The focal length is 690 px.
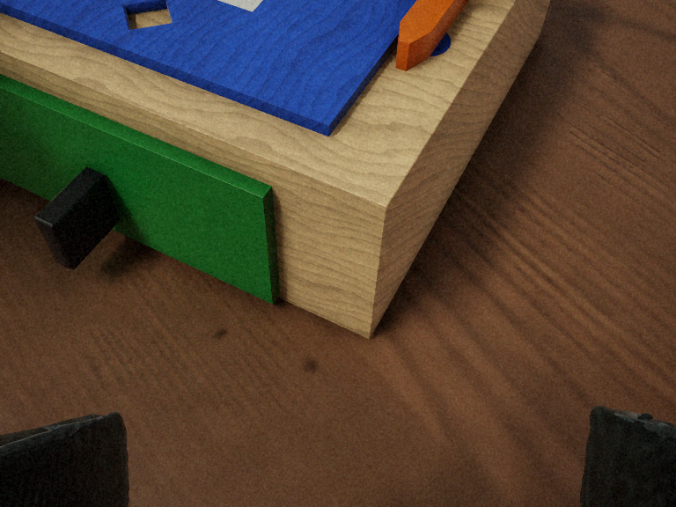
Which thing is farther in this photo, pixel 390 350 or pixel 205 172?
pixel 390 350

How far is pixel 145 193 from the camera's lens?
0.836 ft

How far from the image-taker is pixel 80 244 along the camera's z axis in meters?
0.260

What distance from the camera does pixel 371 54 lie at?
23.9cm

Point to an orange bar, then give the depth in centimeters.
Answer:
[412,31], 23.6 centimeters

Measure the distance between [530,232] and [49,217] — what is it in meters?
0.197

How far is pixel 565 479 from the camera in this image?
238 mm

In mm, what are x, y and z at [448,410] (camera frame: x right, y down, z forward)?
(41, 58, 252)

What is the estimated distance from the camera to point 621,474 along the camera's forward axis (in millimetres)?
70

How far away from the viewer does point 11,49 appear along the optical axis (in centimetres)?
24.3

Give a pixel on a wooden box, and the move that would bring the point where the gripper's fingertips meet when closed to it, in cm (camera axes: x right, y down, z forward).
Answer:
(341, 260), offset (-0.1, -2.1, 15.8)

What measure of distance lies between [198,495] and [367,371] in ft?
0.247

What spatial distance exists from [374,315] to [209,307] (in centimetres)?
6.8

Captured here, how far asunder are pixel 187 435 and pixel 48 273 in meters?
0.095

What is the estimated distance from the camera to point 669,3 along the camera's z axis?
1.353 ft

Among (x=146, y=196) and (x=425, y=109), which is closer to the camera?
(x=425, y=109)

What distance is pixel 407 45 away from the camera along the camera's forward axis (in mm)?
233

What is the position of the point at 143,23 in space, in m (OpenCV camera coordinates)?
(-0.072, -0.085, 0.254)

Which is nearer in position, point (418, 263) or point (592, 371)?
point (592, 371)
